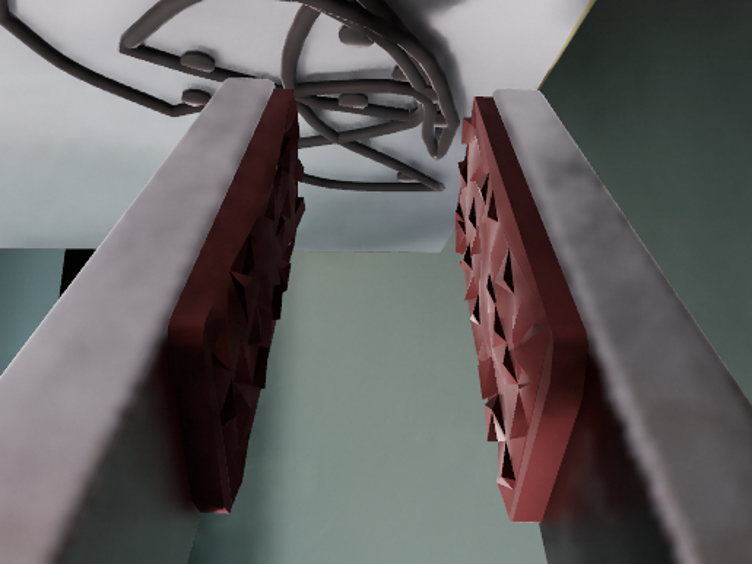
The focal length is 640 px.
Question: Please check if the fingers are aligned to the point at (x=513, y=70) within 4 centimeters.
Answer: yes

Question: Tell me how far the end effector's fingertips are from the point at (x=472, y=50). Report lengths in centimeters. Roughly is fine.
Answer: 4

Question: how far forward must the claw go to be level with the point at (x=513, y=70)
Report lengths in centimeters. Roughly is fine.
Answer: 4

